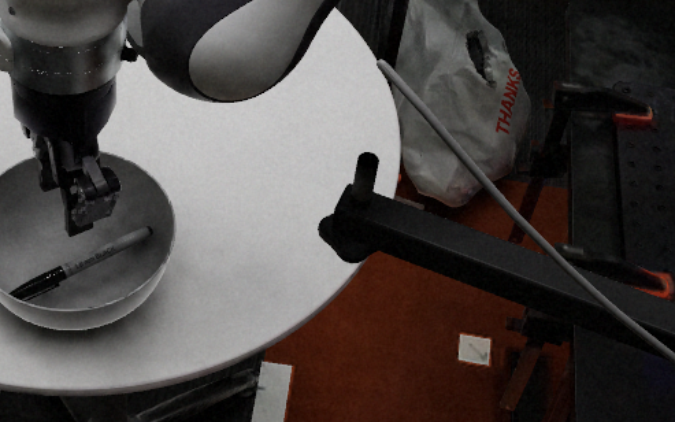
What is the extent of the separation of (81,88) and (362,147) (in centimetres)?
43.1

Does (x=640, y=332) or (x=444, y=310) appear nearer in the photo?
(x=640, y=332)

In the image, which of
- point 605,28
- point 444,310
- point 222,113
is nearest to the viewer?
point 222,113

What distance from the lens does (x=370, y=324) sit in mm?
1951

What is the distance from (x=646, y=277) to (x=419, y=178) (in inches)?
37.97

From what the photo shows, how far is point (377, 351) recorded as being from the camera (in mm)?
1920

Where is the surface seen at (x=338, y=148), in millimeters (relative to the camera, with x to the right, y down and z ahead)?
(1, -61, 1190)

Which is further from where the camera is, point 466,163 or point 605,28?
point 605,28

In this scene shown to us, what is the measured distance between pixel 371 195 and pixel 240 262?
0.525 metres

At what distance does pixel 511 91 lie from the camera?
6.656ft

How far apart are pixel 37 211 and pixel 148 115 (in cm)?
16.6

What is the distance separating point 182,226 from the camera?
1.108 m

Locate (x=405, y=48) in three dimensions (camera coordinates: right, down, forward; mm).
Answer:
(118, -280, 2109)

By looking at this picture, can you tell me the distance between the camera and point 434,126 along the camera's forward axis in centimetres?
47.5

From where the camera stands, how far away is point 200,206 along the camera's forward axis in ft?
3.692

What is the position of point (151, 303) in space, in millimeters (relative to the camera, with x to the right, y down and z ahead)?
(-161, 80, 1053)

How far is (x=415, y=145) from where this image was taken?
79.70 inches

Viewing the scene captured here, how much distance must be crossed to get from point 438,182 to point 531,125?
35.1cm

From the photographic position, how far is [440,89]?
6.636 ft

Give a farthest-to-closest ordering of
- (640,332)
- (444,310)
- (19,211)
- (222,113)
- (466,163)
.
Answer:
1. (444,310)
2. (222,113)
3. (19,211)
4. (640,332)
5. (466,163)

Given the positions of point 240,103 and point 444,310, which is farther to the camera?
point 444,310

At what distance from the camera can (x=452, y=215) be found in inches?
83.15

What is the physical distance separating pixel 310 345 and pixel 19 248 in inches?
35.42
